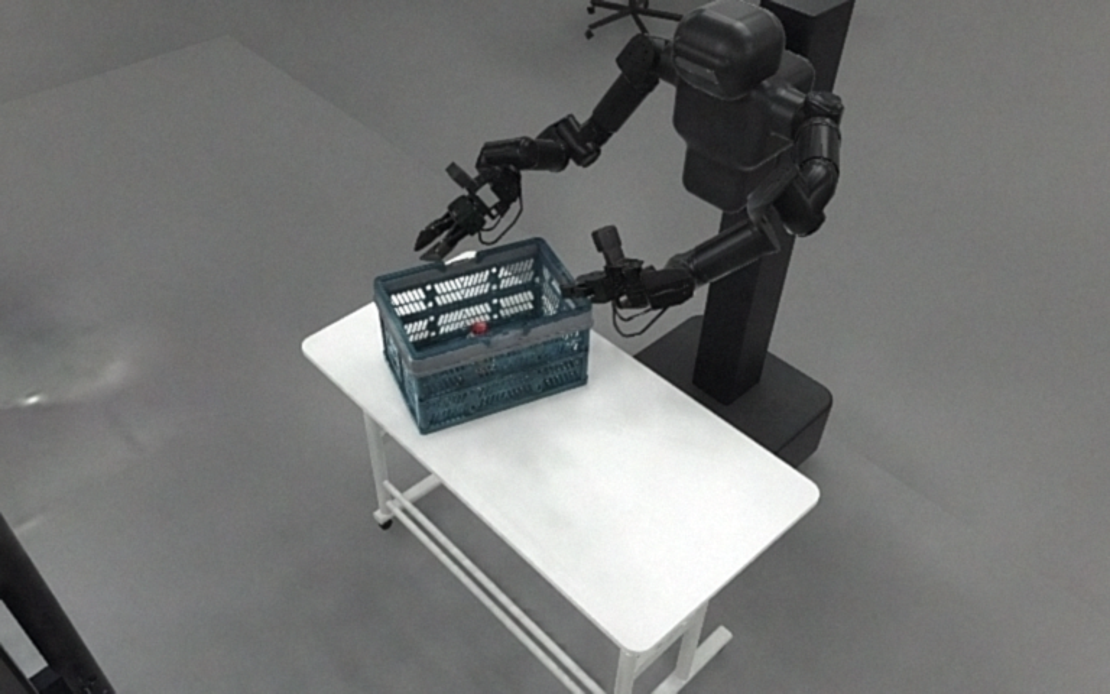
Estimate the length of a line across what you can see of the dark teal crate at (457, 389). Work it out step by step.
Actual size: about 37.6 cm
Opposite edges: (469, 259), (507, 408)
Apparent size = sqrt((507 - 469)^2 + (408 - 259)^2) = 154 px
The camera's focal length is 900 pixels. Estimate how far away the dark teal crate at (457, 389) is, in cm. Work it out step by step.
Depth = focal length * actual size / apparent size = 900 * 37.6 / 154 = 219.7 cm
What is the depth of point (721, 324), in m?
2.651
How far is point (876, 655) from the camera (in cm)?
254.5
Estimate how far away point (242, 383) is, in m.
3.269
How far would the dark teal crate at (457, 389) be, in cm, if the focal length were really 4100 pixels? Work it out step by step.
Depth = focal length * actual size / apparent size = 4100 * 37.6 / 154 = 1001.0 cm
